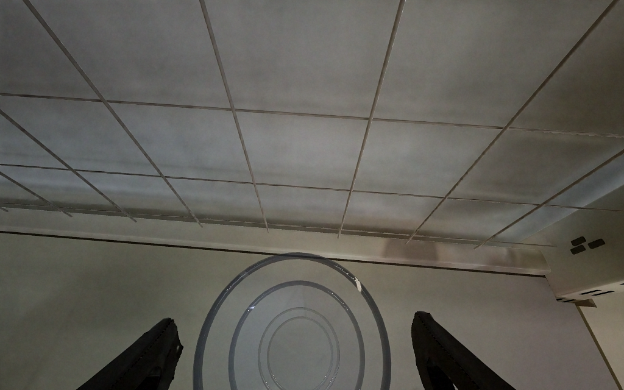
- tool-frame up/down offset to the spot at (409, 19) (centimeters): 11.2 up
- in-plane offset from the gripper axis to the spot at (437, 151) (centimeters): 10.7 to the right, 3.5 up
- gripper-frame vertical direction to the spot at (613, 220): down
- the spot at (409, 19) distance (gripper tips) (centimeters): 14.8
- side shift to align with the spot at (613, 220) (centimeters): 23.9 to the right
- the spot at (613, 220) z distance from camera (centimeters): 18.0
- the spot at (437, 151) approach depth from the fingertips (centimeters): 11.6
